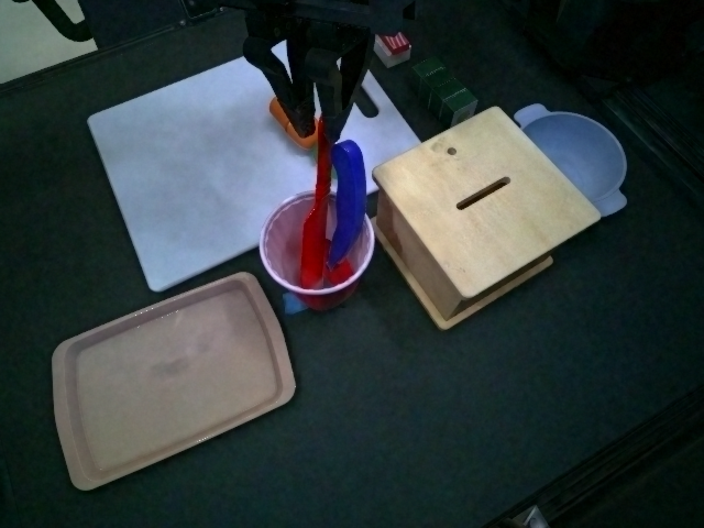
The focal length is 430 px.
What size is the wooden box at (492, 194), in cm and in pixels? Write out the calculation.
True span ≈ 18.3 cm
Edge pixels: (393, 264), (547, 157)
Span in the image = √((547 - 393)² + (264 - 157)²) = 188 px
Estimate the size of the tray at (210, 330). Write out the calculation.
True span ≈ 22.9 cm
Edge pixels: (56, 424), (282, 331)
Span in the image = √((282 - 56)² + (424 - 331)²) = 244 px
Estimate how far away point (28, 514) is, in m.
0.395
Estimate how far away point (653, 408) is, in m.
0.421
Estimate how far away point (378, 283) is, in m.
0.476
